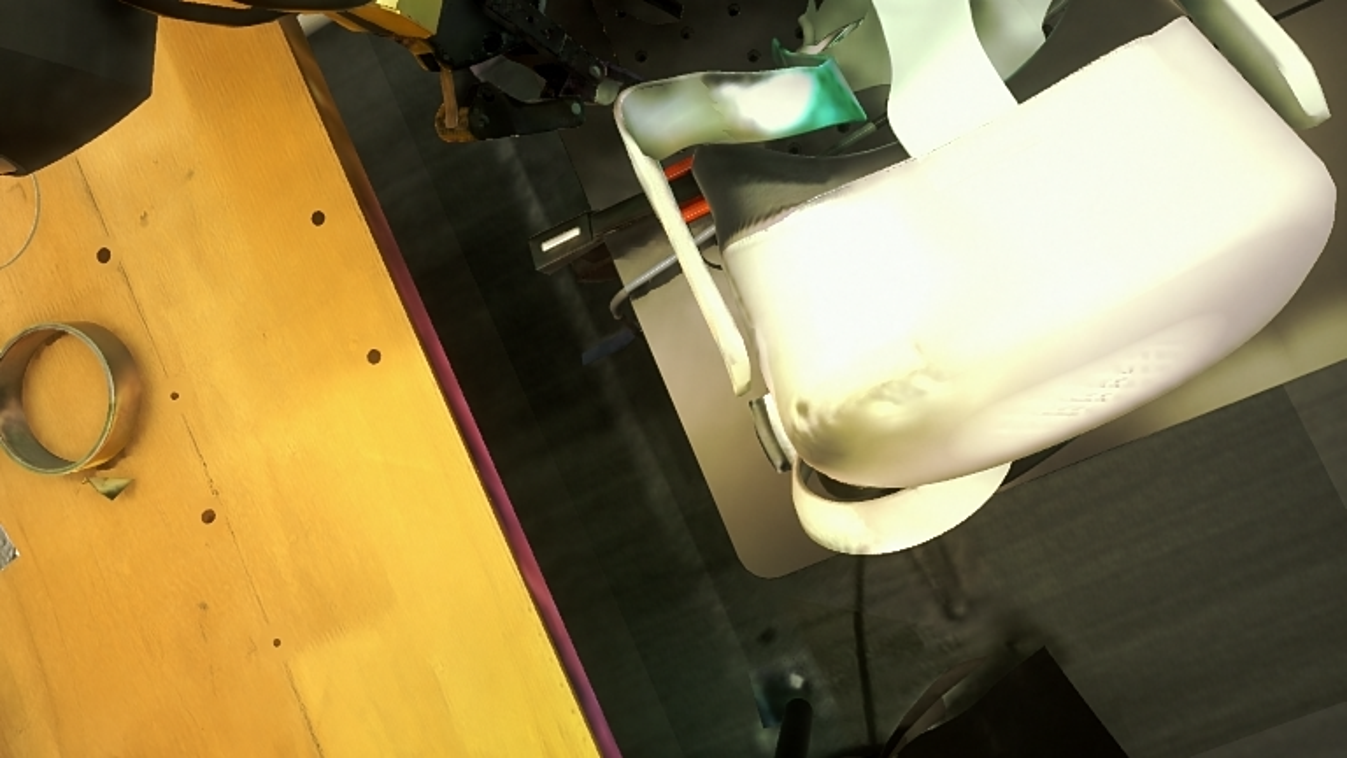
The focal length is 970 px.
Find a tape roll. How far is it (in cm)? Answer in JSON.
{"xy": [121, 432], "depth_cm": 52.8}
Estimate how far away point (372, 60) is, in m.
1.443
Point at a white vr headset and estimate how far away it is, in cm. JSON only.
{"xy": [1051, 288], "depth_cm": 24.6}
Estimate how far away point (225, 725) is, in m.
0.529
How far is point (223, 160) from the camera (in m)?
0.529
